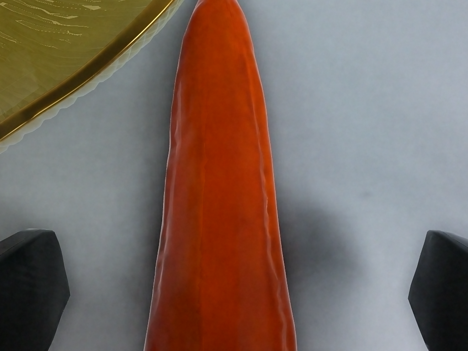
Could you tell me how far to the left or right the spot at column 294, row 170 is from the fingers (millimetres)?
right by 17 millimetres
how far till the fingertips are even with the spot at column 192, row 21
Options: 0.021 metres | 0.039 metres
0.039 metres
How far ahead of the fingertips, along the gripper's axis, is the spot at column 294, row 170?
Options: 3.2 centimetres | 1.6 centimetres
3.2 centimetres
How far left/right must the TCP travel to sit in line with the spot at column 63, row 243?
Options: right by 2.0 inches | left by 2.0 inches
left by 2.0 inches
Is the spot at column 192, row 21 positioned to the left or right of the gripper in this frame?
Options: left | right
left
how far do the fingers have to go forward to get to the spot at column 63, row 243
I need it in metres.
0.019 metres
